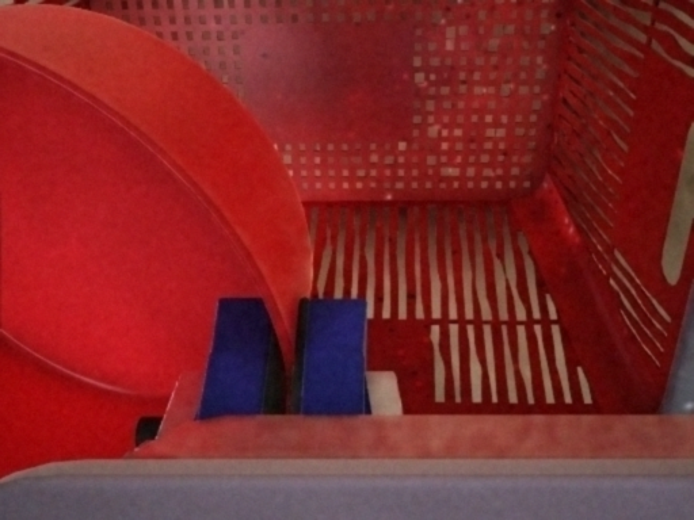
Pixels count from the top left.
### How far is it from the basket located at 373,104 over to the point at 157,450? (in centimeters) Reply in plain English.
Best guess: 33.3 centimeters.

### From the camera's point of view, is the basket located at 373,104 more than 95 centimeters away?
No.

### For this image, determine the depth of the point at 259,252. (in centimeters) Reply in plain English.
Around 12.7 centimeters.

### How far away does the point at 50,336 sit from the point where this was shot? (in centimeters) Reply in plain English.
The camera is 20.2 centimeters from the point at 50,336.

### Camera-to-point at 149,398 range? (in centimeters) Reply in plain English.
The depth is 20.4 centimeters.

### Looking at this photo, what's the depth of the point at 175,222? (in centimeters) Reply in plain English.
Estimated at 17.5 centimeters.

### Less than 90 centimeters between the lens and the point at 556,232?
Yes.

